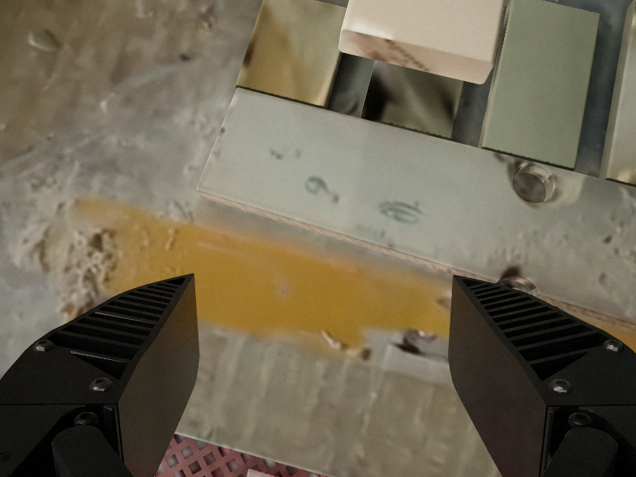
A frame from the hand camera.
| depth to the spot at (478, 317) | 0.149 meters |
| the block at (546, 59) depth estimate | 0.355 meters |
| depth reading for the spot at (544, 293) | 0.322 meters |
| 3D dist the spot at (625, 62) to the block at (546, 59) | 0.042 meters |
| the spot at (544, 293) ↔ the spot at (291, 134) distance | 0.143 meters |
| lens-to-spot at (233, 191) distance | 0.331 meters |
| the spot at (625, 62)/the spot at (134, 393) farther from lens | The spot at (625, 62) |
